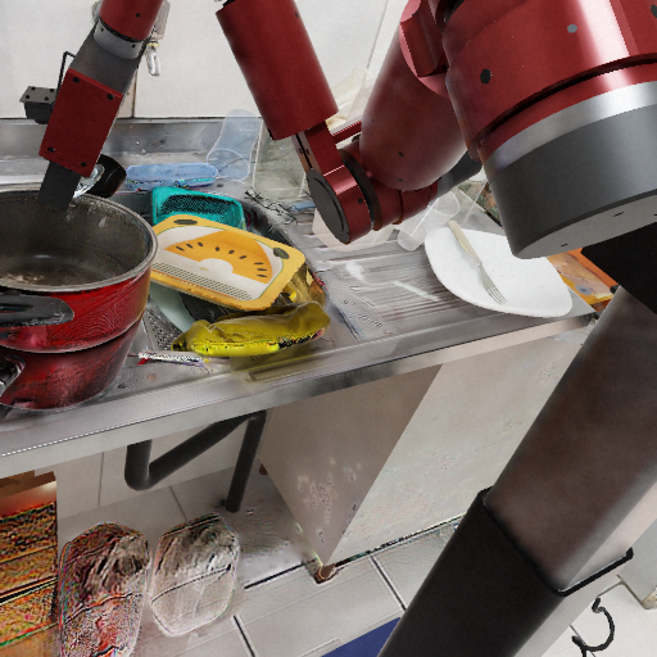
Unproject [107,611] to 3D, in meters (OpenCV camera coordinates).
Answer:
(-0.395, 0.505, 1.267)

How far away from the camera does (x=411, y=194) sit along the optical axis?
0.62 meters

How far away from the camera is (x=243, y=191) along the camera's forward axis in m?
1.12

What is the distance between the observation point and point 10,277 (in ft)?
2.38

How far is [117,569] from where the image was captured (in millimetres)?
1319

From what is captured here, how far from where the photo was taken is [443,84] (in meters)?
0.43

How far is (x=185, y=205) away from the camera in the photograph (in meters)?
1.09

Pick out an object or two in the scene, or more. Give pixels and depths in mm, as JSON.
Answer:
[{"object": "light blue oval tray", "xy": [140, 180], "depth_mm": 1033}, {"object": "orange kitchen board", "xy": [191, 252], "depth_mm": 980}, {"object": "yellow cloth", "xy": [220, 341], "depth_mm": 787}]

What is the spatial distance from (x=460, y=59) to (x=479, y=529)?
735 mm

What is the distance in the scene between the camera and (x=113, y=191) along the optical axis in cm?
76.0

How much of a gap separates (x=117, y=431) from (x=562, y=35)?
55.7cm

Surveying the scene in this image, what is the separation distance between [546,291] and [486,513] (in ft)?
1.20

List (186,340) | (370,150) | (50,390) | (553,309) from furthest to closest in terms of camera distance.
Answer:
(553,309), (186,340), (50,390), (370,150)

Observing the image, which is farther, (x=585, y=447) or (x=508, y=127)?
(x=585, y=447)

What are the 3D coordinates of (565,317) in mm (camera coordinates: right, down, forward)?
(358, -16, 1075)

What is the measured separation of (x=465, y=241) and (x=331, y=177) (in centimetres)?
56.3

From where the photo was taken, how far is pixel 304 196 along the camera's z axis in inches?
45.81

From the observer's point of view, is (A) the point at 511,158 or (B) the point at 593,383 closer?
(A) the point at 511,158
